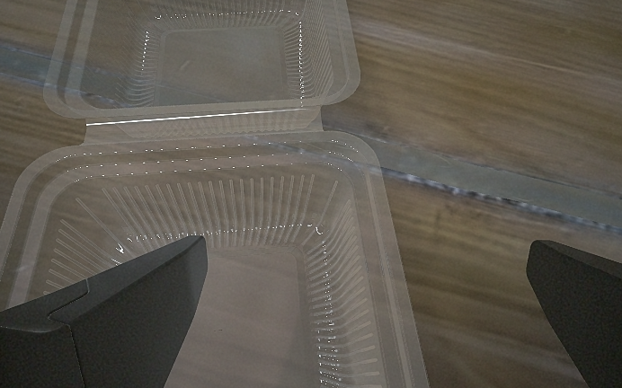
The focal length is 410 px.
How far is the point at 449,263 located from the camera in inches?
7.23

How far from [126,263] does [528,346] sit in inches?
6.26

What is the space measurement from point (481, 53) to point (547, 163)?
0.271ft

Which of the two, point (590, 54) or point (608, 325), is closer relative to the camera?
point (608, 325)

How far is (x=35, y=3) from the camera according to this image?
0.26m

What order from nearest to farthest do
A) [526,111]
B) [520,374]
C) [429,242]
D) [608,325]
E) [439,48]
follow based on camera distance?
[608,325] → [520,374] → [429,242] → [526,111] → [439,48]

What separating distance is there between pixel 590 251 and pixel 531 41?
0.460ft

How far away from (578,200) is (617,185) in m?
0.03

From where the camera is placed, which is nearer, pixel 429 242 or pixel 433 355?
pixel 433 355

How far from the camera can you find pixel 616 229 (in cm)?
19.5

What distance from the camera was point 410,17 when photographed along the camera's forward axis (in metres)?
0.27

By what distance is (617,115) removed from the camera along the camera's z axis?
0.23 m

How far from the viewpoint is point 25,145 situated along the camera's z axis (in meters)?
0.21

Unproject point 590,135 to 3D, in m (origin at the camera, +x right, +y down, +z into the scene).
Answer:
(0.152, -0.032, 0.222)

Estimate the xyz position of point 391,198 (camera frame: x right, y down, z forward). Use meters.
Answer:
(0.039, 0.002, 0.199)

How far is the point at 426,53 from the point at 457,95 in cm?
3.6

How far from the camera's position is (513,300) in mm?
176

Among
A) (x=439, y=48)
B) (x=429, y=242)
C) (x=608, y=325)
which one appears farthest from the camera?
(x=439, y=48)

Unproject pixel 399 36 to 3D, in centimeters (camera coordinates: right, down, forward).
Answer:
(5.5, -9.9, 25.6)

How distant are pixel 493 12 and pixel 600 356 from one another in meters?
0.25

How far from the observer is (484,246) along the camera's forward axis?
0.19 m

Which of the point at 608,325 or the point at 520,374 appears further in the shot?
the point at 520,374

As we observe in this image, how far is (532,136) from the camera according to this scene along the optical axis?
22.0cm
